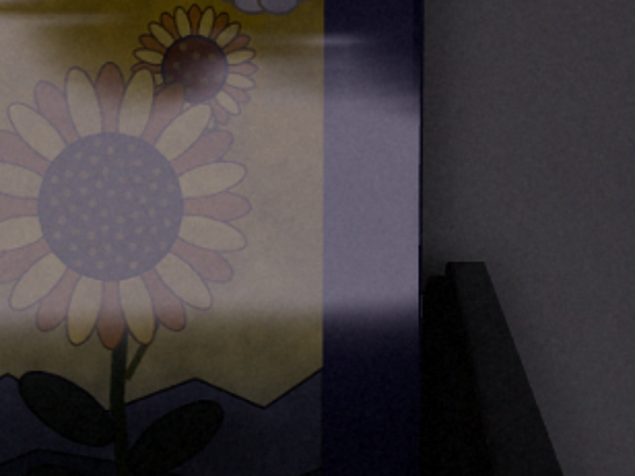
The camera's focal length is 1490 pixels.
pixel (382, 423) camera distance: 15.0 cm.
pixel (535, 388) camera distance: 18.5 cm.
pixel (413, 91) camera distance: 14.9 cm.
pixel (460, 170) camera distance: 18.6 cm.
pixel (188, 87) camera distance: 14.7 cm.
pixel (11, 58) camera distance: 14.5 cm.
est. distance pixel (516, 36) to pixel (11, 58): 7.0 cm.
